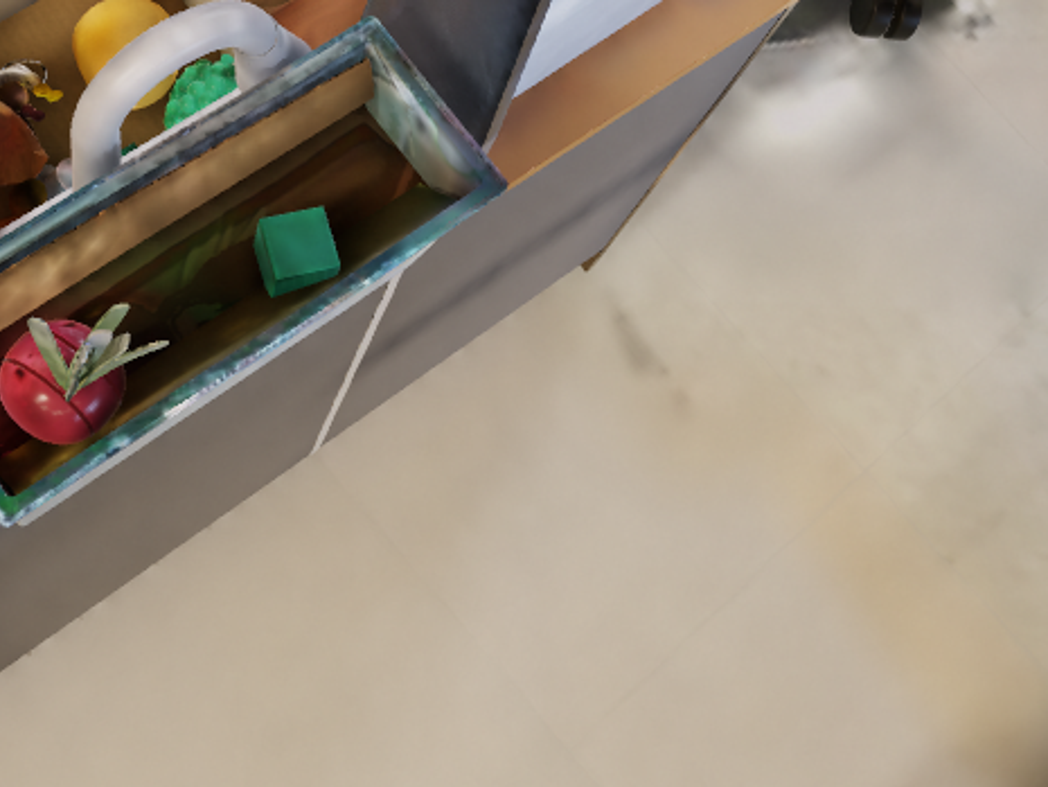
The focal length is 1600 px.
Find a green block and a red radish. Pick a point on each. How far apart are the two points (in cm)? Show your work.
Green block: pixel (300, 249), depth ≈ 69.2 cm
Red radish: pixel (41, 388), depth ≈ 64.1 cm
Gap across the image ≈ 11.7 cm
Depth gap = 69.2 - 64.1 = 5.1 cm
Straight-line distance = √(gap across the image² + depth gap²) = √(11.7² + 5.1²) = 12.8 cm
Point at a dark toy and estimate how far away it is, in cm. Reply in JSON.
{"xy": [16, 75], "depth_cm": 92.1}
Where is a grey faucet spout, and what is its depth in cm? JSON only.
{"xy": [262, 34], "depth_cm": 67.4}
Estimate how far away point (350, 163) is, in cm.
74.1
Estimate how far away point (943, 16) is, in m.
1.694
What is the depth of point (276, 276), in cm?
68.6
